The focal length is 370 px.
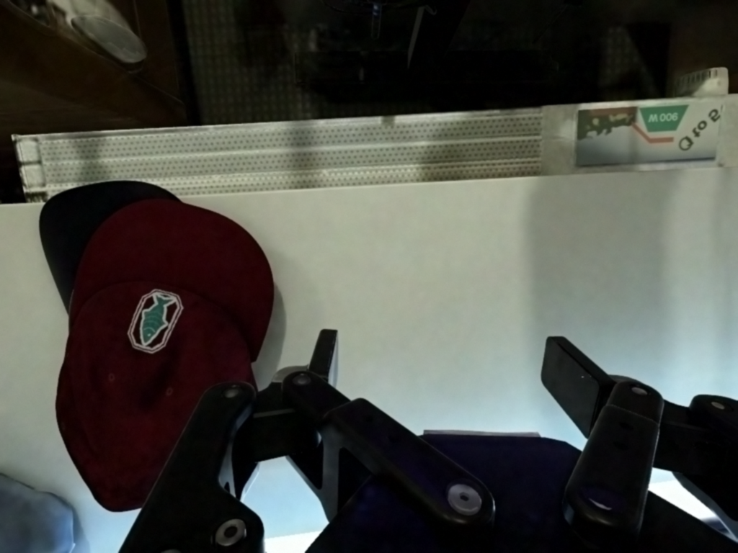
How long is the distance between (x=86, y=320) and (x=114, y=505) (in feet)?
0.53

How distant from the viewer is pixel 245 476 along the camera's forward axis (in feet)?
0.34

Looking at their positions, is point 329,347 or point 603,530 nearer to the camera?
point 603,530

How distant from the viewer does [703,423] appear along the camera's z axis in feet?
0.34

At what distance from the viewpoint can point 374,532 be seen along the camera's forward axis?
0.215ft

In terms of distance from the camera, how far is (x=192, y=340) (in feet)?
1.02

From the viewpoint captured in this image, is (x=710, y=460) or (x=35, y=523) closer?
(x=710, y=460)

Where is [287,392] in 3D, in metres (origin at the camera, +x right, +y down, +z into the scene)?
(-0.023, 0.033, 0.106)

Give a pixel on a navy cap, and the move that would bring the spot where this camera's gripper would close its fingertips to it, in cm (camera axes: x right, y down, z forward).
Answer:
(69, 212), offset (-30.8, -8.9, 17.6)

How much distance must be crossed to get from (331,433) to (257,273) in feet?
0.93

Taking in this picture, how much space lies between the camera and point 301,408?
0.10m

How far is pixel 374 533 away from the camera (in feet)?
0.21

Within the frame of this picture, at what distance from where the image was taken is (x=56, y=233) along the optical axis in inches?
13.91

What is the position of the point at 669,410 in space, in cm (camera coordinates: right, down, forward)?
(8.8, 3.9, 10.9)

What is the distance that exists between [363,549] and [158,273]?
1.098 ft

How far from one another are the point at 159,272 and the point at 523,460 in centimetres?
33.9

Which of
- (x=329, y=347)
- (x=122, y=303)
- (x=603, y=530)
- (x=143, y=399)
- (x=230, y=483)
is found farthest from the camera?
(x=122, y=303)

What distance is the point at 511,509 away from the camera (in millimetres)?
71
